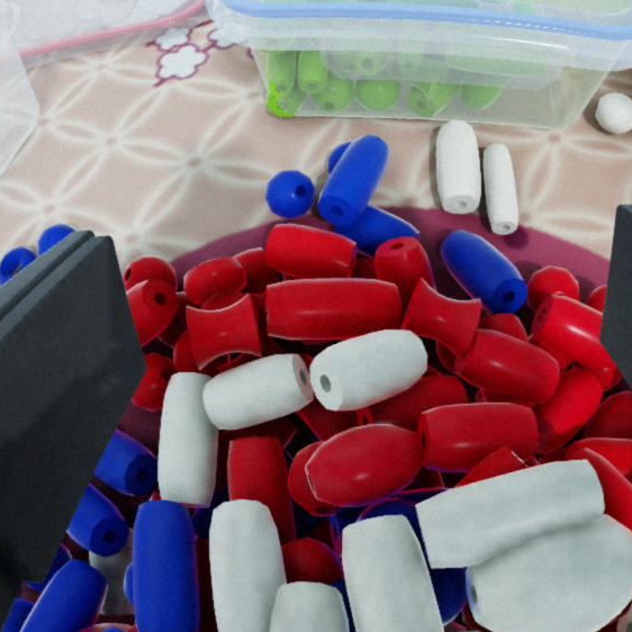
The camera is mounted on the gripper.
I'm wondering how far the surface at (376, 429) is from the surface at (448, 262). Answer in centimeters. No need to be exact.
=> 7 cm.
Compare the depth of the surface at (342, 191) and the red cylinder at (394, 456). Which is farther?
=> The surface at (342, 191).
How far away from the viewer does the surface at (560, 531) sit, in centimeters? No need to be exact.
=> 8 cm.
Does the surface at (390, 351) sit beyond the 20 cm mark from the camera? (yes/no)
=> No.
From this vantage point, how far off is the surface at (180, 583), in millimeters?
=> 102 mm.
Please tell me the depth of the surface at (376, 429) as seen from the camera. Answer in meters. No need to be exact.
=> 0.11 m.
